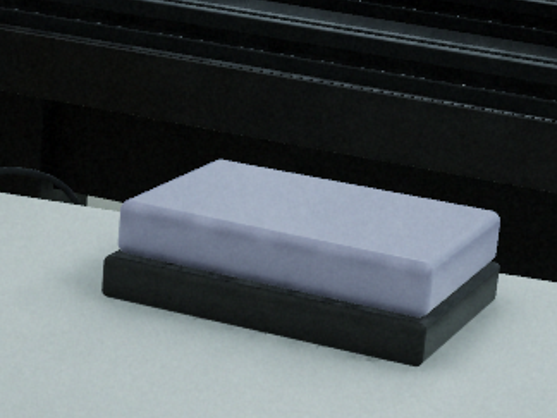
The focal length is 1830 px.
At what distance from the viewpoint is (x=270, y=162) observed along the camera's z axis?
81.4cm

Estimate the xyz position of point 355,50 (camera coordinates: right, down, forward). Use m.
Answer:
(0.030, -0.063, 0.726)

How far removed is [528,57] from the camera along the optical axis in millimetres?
713

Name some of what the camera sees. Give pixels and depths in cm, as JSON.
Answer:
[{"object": "pale lavender block", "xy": [174, 233], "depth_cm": 48.8}]

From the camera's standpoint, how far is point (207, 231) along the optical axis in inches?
19.04

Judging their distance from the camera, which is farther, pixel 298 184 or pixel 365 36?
pixel 365 36

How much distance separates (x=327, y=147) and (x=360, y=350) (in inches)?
10.70

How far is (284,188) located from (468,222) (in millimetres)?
54

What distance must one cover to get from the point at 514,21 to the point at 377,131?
0.555 ft

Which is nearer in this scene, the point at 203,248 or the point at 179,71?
the point at 203,248

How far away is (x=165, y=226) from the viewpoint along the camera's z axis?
0.488 m

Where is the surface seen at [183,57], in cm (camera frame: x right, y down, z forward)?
(-3.9, -6.2, 75.1)

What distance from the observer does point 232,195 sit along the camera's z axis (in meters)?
0.508

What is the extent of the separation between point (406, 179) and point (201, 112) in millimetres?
99

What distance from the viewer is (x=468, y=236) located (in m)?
0.493

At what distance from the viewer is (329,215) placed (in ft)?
1.630

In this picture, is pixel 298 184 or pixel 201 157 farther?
pixel 201 157

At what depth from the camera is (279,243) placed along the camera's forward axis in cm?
47.6
